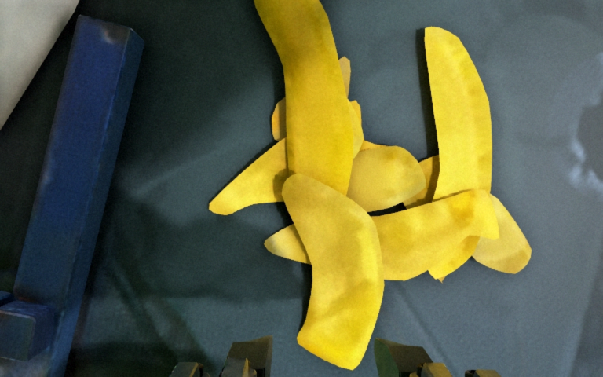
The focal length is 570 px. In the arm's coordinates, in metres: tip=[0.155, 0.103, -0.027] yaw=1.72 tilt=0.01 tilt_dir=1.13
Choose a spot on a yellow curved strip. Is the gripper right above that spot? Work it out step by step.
Yellow curved strip: at (330, 225)
Going straight down, the gripper lands at: (318, 311)
Gap right in the picture ≈ 0.004 m
Gap up in the picture ≈ 0.044 m
Picture right, in the arm's axes = (cos(yaw), sin(yaw)) = (cos(1.72), sin(1.72)) = (-0.149, 0.989)
Picture up, in the arm's axes = (-sin(yaw), cos(yaw)) = (-0.989, -0.149)
Move = gap right · picture right + gap up · picture up = 0.004 · (-0.149, 0.989) + 0.044 · (-0.989, -0.149) = (-0.044, -0.003) m
New position = tip + move = (0.155, 0.103) + (-0.044, -0.003) = (0.111, 0.100) m
Length of the move = √((-0.044)² + (-0.003)²) = 0.044 m
Lined up (within 0.02 m)? 0.044 ≥ 0.02, so no
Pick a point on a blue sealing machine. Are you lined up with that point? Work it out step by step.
Blue sealing machine: at (80, 198)
Going straight down, the gripper lands at: (318, 311)
Gap right in the picture ≈ -0.111 m
Gap up in the picture ≈ 0.053 m
Picture right, in the arm's axes = (cos(yaw), sin(yaw)) = (cos(1.72), sin(1.72)) = (-0.149, 0.989)
Picture up, in the arm's axes = (-sin(yaw), cos(yaw)) = (-0.989, -0.149)
Move = gap right · picture right + gap up · picture up = -0.111 · (-0.149, 0.989) + 0.053 · (-0.989, -0.149) = (-0.036, -0.118) m
New position = tip + move = (0.155, 0.103) + (-0.036, -0.118) = (0.119, -0.015) m
Length of the move = √((-0.036)² + (-0.118)²) = 0.123 m
Lined up (within 0.02 m)? 0.123 ≥ 0.02, so no
